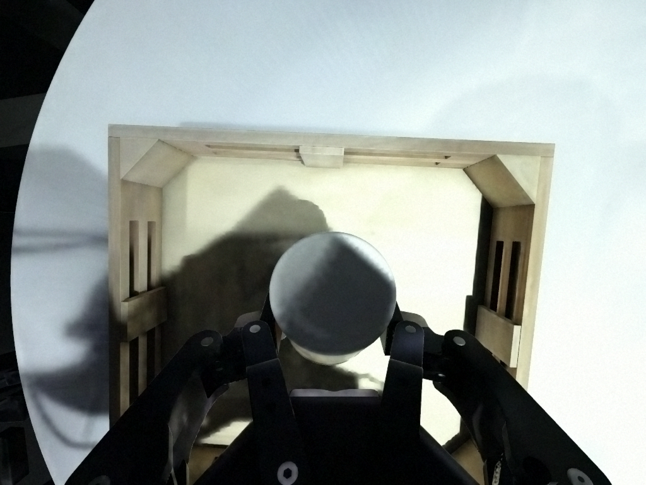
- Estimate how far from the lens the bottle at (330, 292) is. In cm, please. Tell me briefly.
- From the viewpoint of this photo, the bottle at (330, 292) is 11.9 centimetres away.
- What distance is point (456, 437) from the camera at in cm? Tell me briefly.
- The camera is separated from point (456, 437) by 24.7 centimetres.
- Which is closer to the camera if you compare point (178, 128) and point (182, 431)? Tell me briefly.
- Of point (178, 128) and point (182, 431), nearest the camera position is point (182, 431).
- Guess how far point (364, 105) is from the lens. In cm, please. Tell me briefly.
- Point (364, 105) has a depth from the camera of 23.2 centimetres.
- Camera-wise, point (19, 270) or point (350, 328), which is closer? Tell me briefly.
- Measured from the camera, the closer of point (19, 270) and point (350, 328) is point (350, 328).
